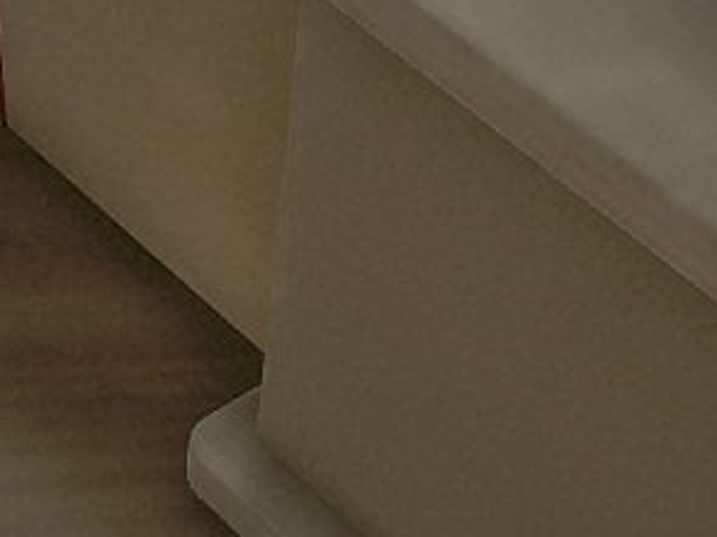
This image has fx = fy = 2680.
real distance the point at (91, 176) to the point at (290, 511) - 0.076 m
depth of the point at (419, 91) - 0.318 m
nearer the camera, the point at (290, 511) or the point at (591, 263) - The point at (591, 263)
the point at (458, 460) observed depth - 0.347 m
the point at (334, 426) distance from lens - 0.367 m
